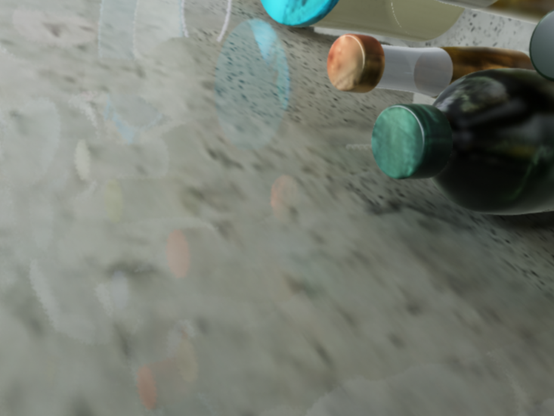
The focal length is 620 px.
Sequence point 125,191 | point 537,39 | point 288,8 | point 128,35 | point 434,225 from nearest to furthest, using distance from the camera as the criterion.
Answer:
1. point 125,191
2. point 537,39
3. point 434,225
4. point 128,35
5. point 288,8

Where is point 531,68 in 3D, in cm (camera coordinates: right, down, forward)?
(15.2, -8.3, 37.2)

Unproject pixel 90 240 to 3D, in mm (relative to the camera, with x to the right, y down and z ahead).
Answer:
(-60, 10, 202)

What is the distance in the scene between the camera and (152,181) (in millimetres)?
241

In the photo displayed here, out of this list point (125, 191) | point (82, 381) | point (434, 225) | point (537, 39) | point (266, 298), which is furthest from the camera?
point (434, 225)

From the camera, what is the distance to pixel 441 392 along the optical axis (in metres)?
0.202

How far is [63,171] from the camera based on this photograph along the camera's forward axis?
0.742 ft

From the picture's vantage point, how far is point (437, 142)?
0.245m

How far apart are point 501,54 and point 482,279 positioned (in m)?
0.155

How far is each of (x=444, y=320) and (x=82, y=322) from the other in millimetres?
132

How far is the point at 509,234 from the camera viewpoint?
0.312 m

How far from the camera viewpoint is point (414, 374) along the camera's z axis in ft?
0.670

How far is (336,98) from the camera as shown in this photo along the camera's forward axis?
379mm

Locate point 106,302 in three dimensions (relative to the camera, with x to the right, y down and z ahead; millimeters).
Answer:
(-50, 28, 183)

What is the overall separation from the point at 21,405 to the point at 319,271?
116mm

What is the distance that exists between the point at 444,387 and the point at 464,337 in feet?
0.103

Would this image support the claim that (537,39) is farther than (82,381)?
Yes

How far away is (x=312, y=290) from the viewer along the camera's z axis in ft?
0.725

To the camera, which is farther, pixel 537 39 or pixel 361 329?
pixel 537 39

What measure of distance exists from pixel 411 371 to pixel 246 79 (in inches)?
8.07

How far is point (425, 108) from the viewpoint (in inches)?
9.86

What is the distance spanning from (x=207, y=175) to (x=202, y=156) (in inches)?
0.58

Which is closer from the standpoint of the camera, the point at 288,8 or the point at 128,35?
the point at 128,35
